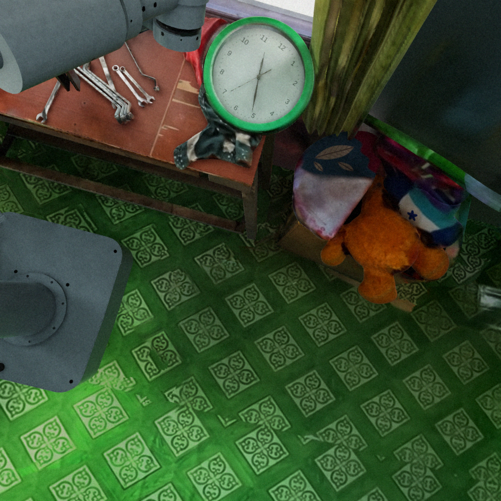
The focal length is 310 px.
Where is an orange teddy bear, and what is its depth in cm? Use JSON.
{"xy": [372, 237], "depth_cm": 98.9}
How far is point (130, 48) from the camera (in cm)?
84.4
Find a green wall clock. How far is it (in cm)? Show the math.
Location: (250, 74)
Edge pixels: (208, 48), (310, 99)
Size in pixels = √((310 - 208)² + (99 - 48)²) = 114 px
Physical size ≈ 28.3 cm
Depth = focal length · physical size / size in pixels = 310 · 28.3 / 114 = 77.0 cm
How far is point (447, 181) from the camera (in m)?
0.960
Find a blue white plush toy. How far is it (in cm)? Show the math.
Location: (426, 215)
Edge pixels: (387, 199), (462, 233)
Size in pixels = √((462 - 387)² + (233 - 199)²) = 82 px
Physical size ≈ 25.3 cm
Depth = focal length · physical size / size in pixels = 310 · 25.3 / 82 = 95.6 cm
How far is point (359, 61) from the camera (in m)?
0.739
